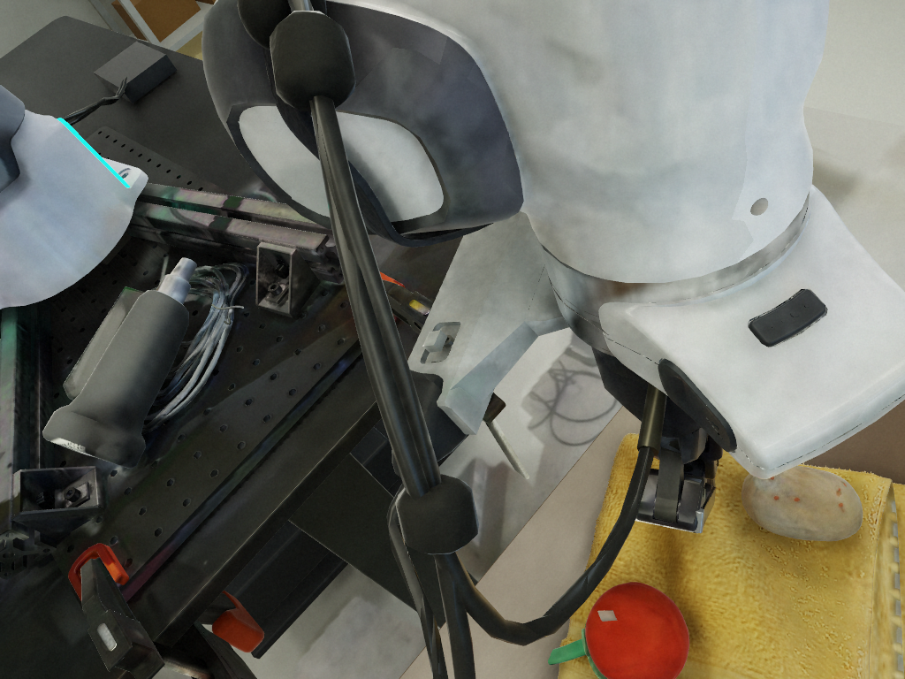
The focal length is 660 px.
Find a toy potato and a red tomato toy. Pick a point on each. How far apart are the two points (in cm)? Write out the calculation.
Toy potato: at (788, 514), depth: about 34.2 cm
Red tomato toy: at (635, 641), depth: about 31.6 cm
Difference across the image: about 10.3 cm
Depth difference = 34.2 - 31.6 = 2.6 cm
Total distance = sqrt(difference across the image^2 + depth difference^2) = sqrt(10.3^2 + 2.6^2) = 10.6 cm
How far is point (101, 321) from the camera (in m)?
0.594
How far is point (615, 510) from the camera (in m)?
0.410
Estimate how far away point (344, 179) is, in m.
0.135
